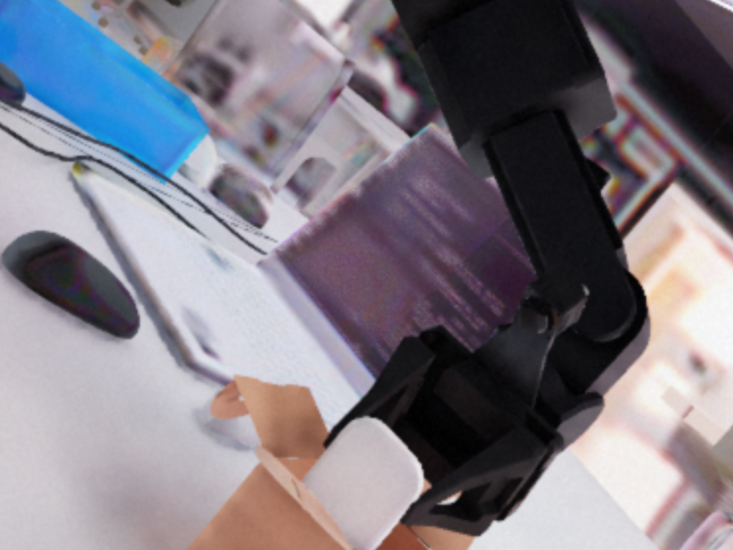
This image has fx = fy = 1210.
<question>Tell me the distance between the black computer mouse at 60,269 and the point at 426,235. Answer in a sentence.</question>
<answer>They're about 47.3 centimeters apart.</answer>
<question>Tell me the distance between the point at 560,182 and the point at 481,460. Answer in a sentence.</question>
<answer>They're about 20.4 centimeters apart.</answer>
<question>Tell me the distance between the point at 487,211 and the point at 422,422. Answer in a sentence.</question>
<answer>They're about 55.0 centimeters apart.</answer>
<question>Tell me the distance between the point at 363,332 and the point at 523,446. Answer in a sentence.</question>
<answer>They're about 58.4 centimeters apart.</answer>
